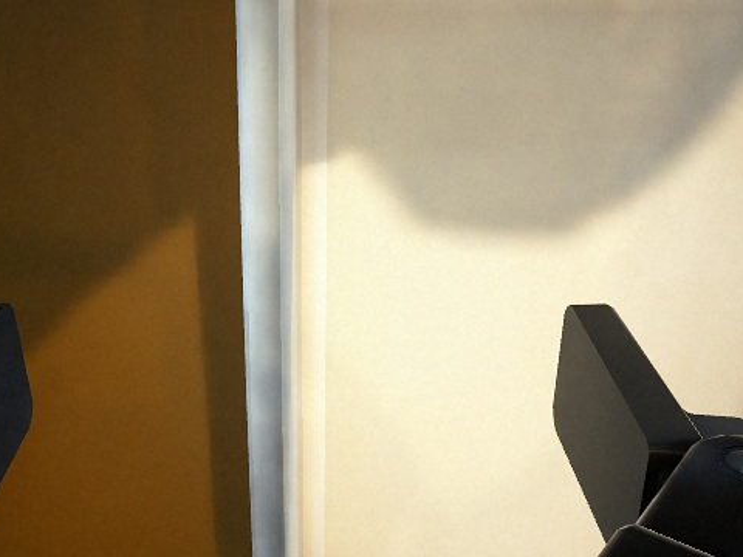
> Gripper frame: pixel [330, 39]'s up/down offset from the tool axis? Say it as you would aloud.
Up by twenty-eight millimetres
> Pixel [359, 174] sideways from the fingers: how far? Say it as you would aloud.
Right by fifteen millimetres
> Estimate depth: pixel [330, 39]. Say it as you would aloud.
Two hundred thirty-seven millimetres
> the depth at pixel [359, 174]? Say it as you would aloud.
Two hundred fifty-four millimetres
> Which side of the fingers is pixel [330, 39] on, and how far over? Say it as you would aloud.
Right by six millimetres
